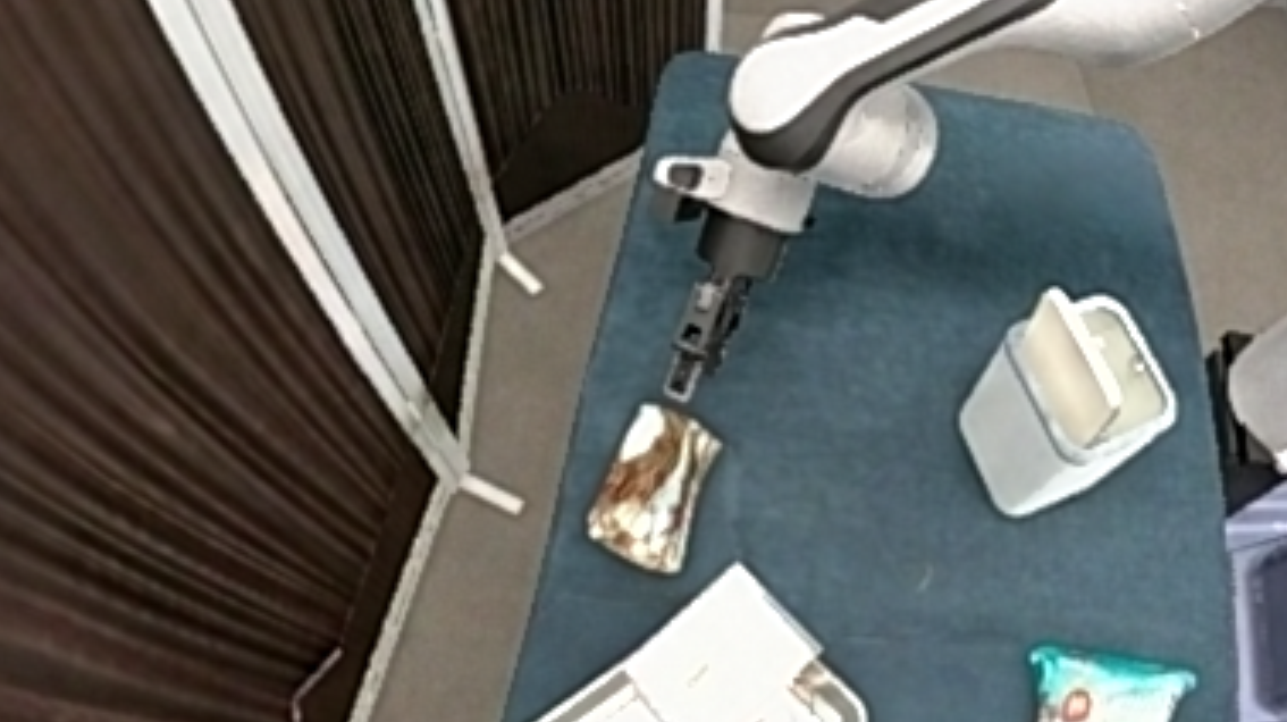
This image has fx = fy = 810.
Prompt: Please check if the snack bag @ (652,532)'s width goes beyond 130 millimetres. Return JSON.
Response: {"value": false}

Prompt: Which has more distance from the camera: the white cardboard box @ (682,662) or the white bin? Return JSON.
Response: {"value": "white bin"}

